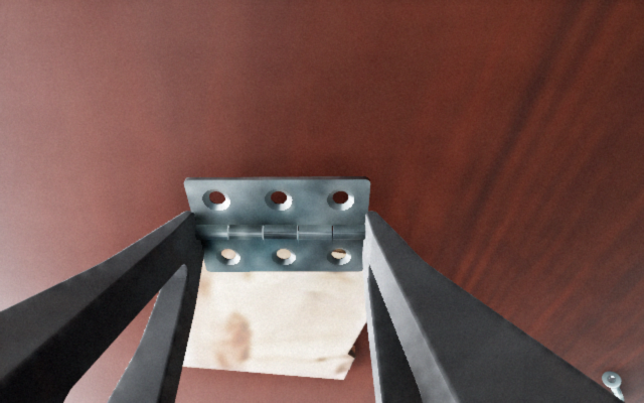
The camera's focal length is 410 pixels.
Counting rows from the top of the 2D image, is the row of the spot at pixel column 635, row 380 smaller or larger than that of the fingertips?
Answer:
Larger.
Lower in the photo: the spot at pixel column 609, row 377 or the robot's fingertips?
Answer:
The spot at pixel column 609, row 377.
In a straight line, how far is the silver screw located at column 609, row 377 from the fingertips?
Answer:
0.188 m.
